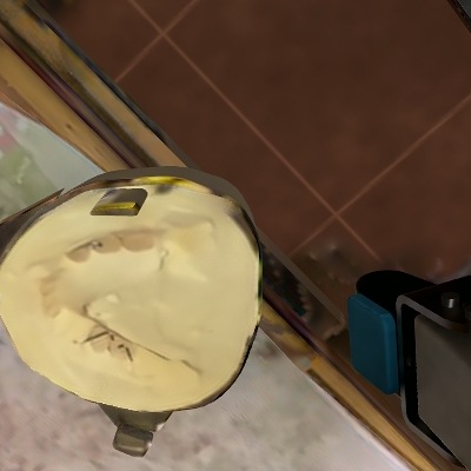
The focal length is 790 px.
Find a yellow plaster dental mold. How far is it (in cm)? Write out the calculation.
Position in the image: (171, 265)
Endpoints: (32, 369), (247, 203)
Apparent span = sqrt((247 - 32)**2 + (369 - 203)**2) = 272 px
True span ~ 10.2 cm
Depth = focal length * true span / apparent span = 790 * 10.2 / 272 = 29.6 cm
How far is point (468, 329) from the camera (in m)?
0.16
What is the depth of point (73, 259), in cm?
28.2
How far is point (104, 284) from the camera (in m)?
0.29
